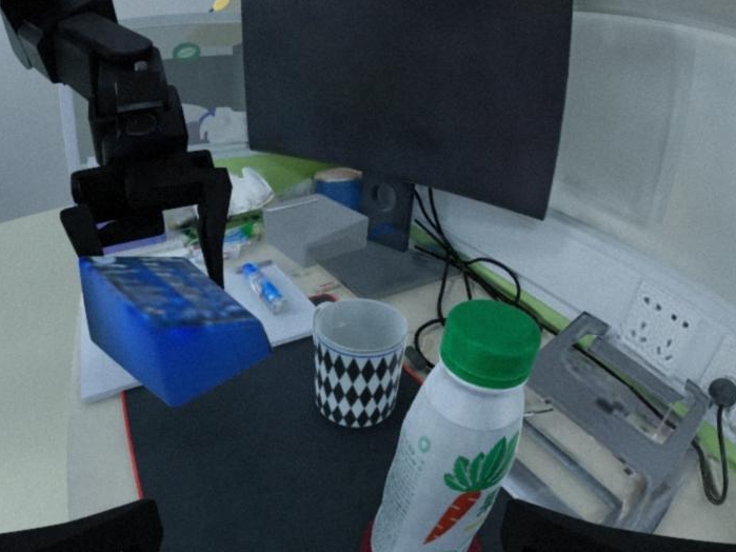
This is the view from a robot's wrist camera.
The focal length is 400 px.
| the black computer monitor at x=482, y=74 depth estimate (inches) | 16.6 |
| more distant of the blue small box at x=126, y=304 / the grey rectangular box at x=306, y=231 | grey rectangular box |
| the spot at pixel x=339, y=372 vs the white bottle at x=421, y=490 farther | spot at pixel x=339, y=372 |
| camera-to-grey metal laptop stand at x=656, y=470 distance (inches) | 9.8 |
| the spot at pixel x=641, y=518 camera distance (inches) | 9.7 |
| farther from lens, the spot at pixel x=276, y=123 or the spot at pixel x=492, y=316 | spot at pixel x=276, y=123 |
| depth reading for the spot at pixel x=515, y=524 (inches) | 3.4 |
